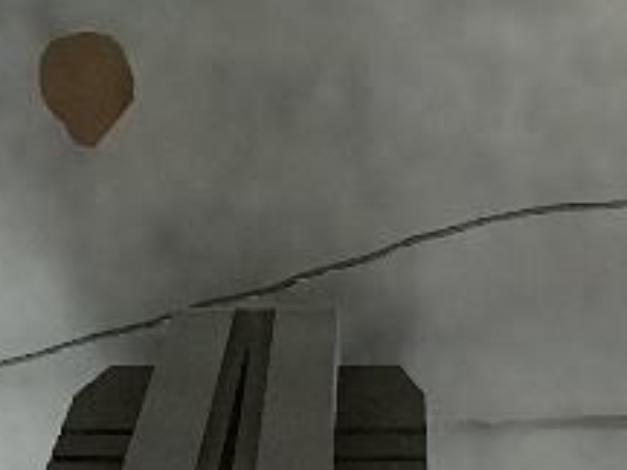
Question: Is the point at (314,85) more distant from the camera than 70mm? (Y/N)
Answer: Y

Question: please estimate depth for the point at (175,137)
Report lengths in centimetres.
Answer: 16.1cm

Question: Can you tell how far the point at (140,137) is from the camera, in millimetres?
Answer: 162mm

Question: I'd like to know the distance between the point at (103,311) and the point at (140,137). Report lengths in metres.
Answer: 0.016m

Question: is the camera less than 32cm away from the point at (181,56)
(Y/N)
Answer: Y

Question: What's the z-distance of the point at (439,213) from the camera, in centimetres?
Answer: 15.7cm

